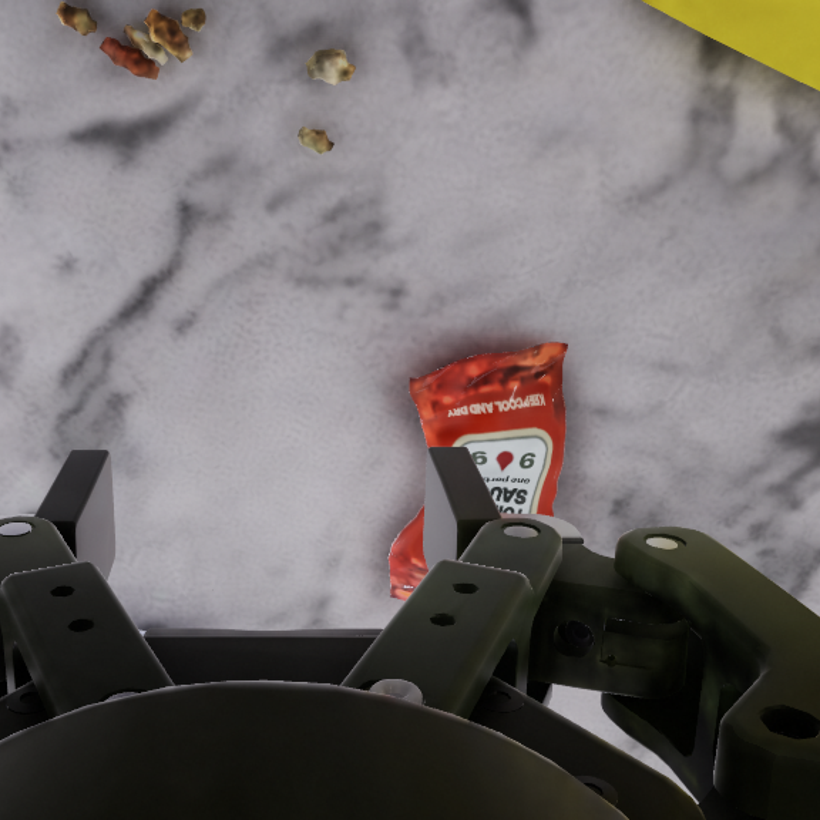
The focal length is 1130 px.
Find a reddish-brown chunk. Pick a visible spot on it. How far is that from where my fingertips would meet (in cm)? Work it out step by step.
Where the fingertips would meet: pixel (271, 491), depth ≈ 21.1 cm
Reddish-brown chunk: pixel (145, 66), depth ≈ 22.0 cm
Forward = object depth - fingertip depth = 22.0 - 21.1 = 0.9 cm
Right of the fingertips ≈ -2.4 cm
Down from the fingertips ≈ -8.2 cm
Distance = √(forward² + right² + down²) = √(0.9² + (-2.4)² + (-8.2)²) = 8.6 cm
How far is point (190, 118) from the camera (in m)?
0.228
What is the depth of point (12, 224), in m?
0.238
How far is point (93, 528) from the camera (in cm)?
18.4
